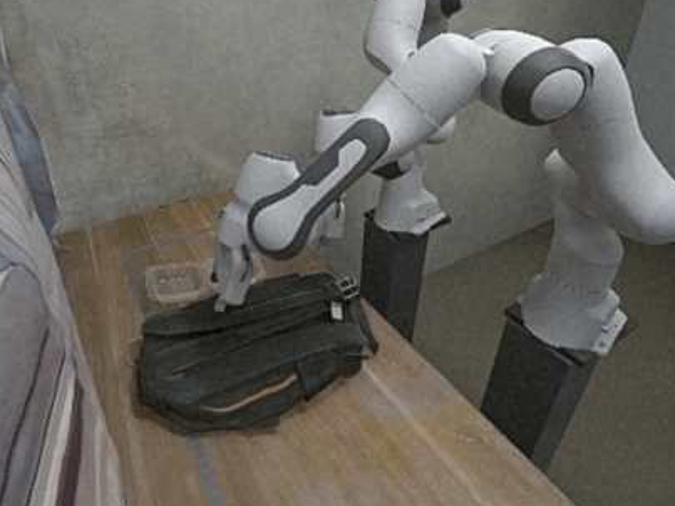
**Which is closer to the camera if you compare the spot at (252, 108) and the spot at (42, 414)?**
spot at (42, 414)

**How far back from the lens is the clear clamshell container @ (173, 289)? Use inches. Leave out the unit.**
40.5

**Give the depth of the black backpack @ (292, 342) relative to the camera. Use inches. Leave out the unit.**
33.4

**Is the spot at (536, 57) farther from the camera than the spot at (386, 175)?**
No

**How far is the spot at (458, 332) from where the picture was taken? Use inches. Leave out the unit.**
86.5

